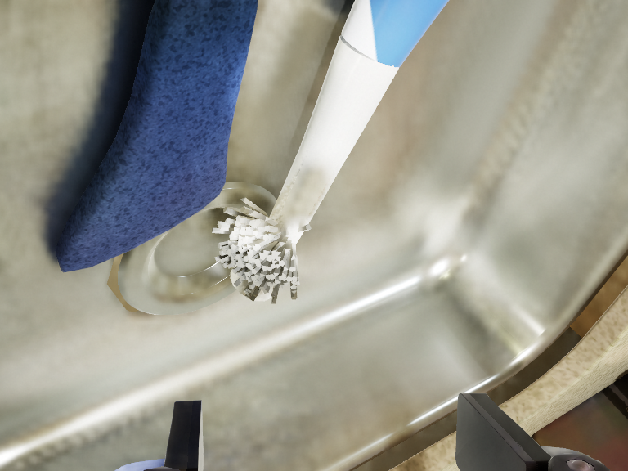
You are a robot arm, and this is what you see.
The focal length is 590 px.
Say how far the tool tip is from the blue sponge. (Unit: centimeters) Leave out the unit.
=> 15.9
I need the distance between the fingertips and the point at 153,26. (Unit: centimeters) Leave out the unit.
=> 16.2
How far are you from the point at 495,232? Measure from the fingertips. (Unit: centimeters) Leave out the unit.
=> 38.0
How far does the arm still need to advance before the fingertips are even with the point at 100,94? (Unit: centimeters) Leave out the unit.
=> 11.4
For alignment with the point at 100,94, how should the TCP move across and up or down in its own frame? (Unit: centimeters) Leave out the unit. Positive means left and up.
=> (8.1, 9.9)
